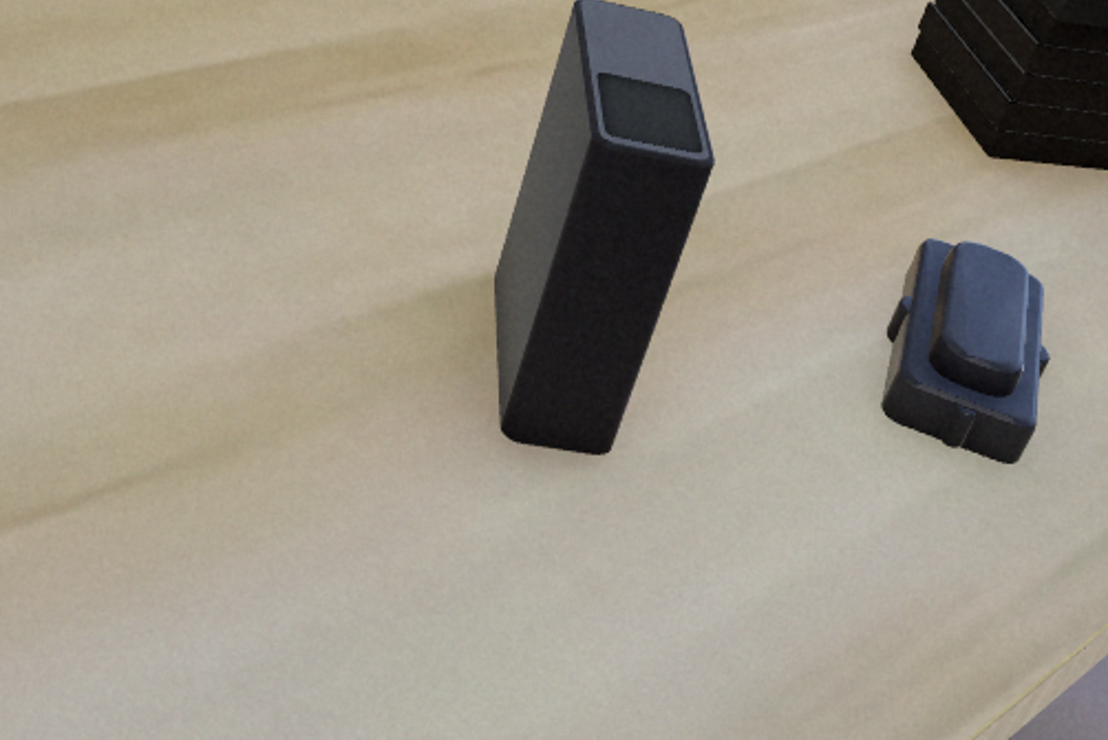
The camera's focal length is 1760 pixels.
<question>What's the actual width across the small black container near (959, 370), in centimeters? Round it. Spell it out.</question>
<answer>five centimetres</answer>
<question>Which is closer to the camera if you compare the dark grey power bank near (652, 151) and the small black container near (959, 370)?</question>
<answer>the dark grey power bank</answer>
